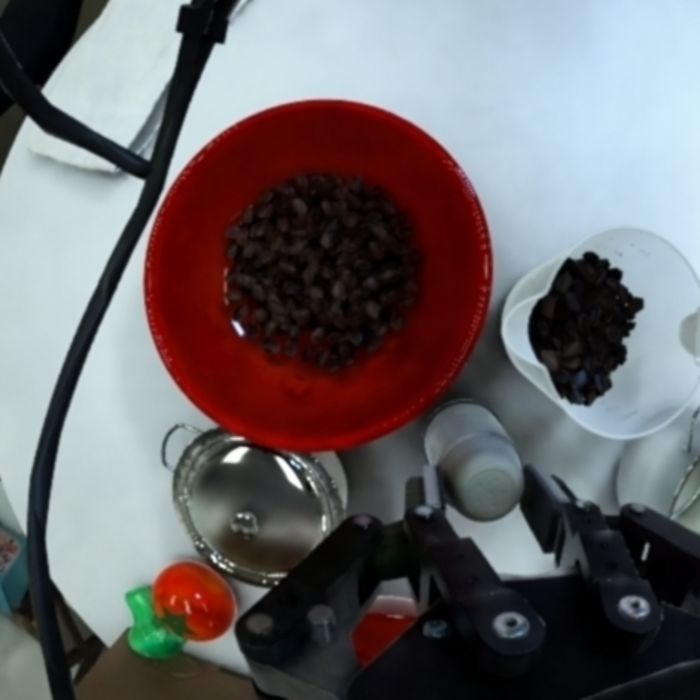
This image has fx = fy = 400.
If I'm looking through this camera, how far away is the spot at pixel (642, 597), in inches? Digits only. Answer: 2.0
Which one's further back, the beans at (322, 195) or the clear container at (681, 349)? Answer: beans
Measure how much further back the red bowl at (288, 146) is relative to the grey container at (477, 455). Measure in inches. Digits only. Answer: 1.8
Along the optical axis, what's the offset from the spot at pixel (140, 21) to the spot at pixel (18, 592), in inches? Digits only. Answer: 18.2
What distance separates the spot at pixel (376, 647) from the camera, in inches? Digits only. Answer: 9.3
